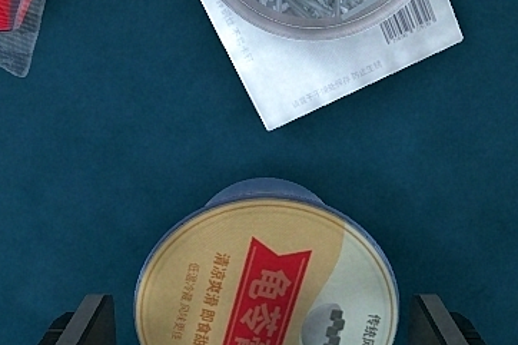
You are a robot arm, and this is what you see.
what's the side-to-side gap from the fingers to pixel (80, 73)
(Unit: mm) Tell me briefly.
Laterally, pixel (80, 73) lies away from the gripper tips by 59 millimeters to the left.
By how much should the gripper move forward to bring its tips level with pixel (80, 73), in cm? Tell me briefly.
In the gripper's forward direction, the gap from the tips to pixel (80, 73) measures 4 centimeters.
